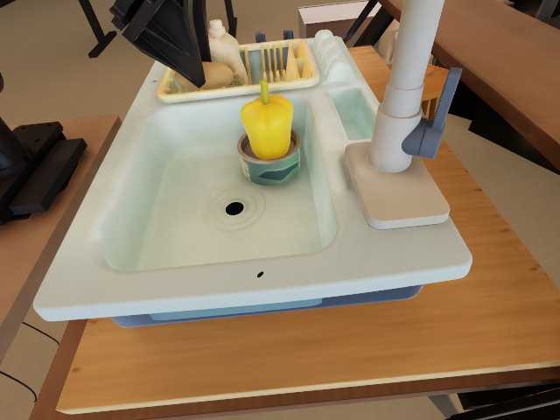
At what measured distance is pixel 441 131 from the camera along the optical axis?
19.3cm

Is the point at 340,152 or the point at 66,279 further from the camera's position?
the point at 340,152

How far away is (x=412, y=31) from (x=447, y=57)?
229 millimetres

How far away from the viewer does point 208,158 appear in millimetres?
360

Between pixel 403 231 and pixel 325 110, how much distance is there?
157mm

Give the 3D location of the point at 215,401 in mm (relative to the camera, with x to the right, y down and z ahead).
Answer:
(-46, 137, 222)

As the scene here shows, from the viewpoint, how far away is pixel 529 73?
294 millimetres

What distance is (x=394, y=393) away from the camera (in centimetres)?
21.7

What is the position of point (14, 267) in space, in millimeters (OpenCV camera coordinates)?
(-288, 62, 336)

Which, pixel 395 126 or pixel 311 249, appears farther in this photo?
pixel 311 249

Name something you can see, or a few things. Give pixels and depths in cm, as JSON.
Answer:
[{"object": "faucet", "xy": [402, 99], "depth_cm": 18.6}, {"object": "yellow bell pepper", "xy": [273, 117], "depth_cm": 26.7}, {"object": "yellow dish rack", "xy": [298, 53], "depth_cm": 41.5}, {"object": "tuna fish can", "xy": [277, 171], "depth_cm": 30.5}]

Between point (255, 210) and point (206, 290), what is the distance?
0.13 meters

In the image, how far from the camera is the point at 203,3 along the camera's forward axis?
31.5cm

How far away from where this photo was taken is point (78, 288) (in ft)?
0.60

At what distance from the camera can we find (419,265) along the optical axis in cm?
17.7

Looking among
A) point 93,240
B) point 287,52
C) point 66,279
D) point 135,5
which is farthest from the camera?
point 287,52

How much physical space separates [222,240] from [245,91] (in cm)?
16.6

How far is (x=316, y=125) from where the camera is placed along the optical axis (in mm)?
285
